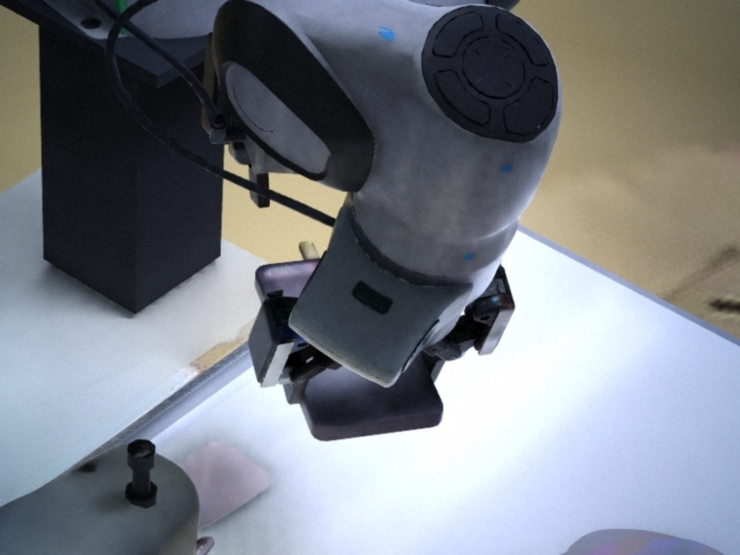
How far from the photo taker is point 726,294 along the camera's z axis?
3.00 metres

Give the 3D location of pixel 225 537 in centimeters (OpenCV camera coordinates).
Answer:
(-8.9, 16.1, 158.6)

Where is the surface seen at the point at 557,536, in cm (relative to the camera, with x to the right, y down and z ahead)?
(11.7, 16.2, 160.5)

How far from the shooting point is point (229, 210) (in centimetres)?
307.0

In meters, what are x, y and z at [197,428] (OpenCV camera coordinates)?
(-0.112, 0.098, 1.663)

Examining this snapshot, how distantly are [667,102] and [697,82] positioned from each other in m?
0.07

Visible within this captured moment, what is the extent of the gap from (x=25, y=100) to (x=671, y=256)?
83.4 centimetres

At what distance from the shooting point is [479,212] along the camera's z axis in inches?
48.81

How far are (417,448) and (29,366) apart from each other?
58.3 cm

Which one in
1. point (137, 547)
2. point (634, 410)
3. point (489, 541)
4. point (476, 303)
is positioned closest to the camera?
point (137, 547)

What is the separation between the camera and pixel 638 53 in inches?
133.46

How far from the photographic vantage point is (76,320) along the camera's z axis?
220.0 centimetres

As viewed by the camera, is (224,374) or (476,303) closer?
(476,303)

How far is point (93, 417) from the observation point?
2104mm

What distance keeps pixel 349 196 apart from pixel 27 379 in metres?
0.88

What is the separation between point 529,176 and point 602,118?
205.5cm

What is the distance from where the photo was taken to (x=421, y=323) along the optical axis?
1.30m

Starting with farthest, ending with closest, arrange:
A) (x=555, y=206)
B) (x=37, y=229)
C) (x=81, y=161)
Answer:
(x=555, y=206)
(x=37, y=229)
(x=81, y=161)

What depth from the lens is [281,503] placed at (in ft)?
5.29

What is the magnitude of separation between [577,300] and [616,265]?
124.9 cm

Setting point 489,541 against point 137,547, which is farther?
point 489,541

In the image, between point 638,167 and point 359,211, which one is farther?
point 638,167

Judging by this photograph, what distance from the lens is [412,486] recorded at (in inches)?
64.28
